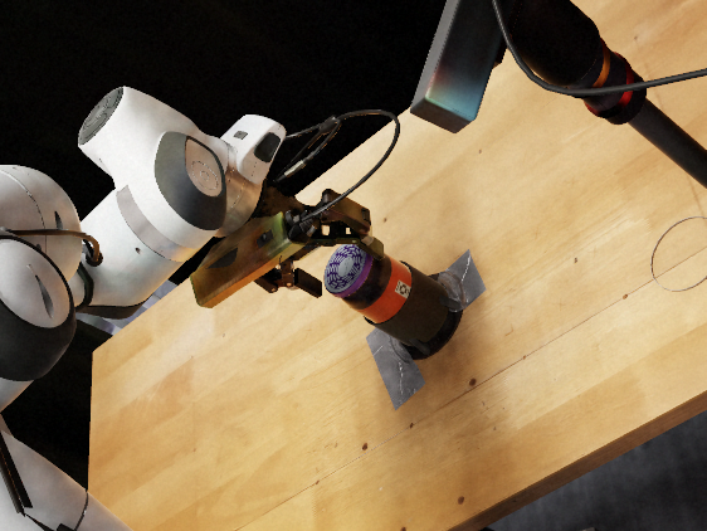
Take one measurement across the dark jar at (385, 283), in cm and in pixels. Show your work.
True size: about 7.1 cm
Edges: (362, 314), (401, 263)
Apparent size = sqrt((401 - 362)^2 + (314 - 263)^2) = 64 px
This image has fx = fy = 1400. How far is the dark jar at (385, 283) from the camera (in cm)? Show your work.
Distance from the camera = focal length * true size / apparent size = 1400 * 7.1 / 64 = 155.3 cm
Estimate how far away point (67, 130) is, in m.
2.10
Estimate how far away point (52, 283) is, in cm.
91.2
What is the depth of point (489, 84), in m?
1.67
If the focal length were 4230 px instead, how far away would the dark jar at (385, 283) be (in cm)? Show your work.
Distance from the camera = focal length * true size / apparent size = 4230 * 7.1 / 64 = 469.3 cm
